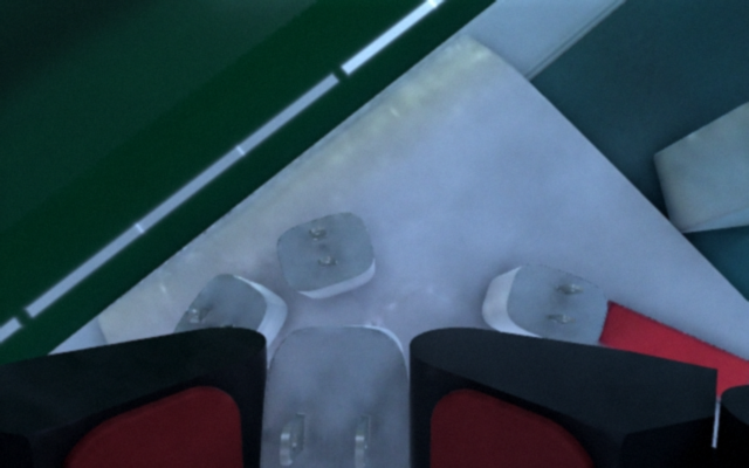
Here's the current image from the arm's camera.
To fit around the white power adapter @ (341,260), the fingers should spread 4.0 cm.
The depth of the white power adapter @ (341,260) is 19.1 cm.
